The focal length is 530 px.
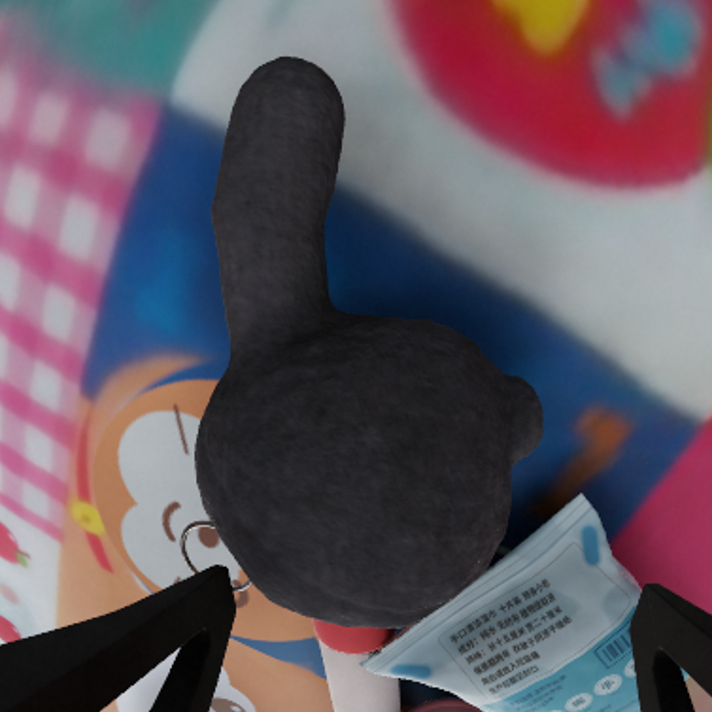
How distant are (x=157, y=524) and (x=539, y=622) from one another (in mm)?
146

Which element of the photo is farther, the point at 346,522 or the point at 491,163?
the point at 491,163

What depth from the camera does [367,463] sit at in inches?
3.88

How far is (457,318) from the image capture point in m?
0.148

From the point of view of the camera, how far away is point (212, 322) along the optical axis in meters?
0.161

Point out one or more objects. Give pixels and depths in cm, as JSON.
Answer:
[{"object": "dark grey plush keyring", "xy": [384, 535], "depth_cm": 9.9}]

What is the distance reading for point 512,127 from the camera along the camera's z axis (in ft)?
0.411

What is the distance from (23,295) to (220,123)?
3.78 inches

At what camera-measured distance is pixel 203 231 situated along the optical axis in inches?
5.92

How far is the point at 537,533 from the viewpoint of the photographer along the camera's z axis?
0.148 m

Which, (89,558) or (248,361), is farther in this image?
(89,558)

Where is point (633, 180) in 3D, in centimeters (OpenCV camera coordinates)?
(7.4, -4.8, 12.3)

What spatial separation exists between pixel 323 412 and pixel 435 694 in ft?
0.604

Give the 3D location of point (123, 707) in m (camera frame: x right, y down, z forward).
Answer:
(-0.149, 0.209, 0.252)

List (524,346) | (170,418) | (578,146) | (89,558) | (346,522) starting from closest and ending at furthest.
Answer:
(346,522)
(578,146)
(524,346)
(170,418)
(89,558)

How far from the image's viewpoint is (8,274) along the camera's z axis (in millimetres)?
163

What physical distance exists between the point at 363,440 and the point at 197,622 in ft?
0.160

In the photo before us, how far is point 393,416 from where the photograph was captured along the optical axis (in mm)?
101
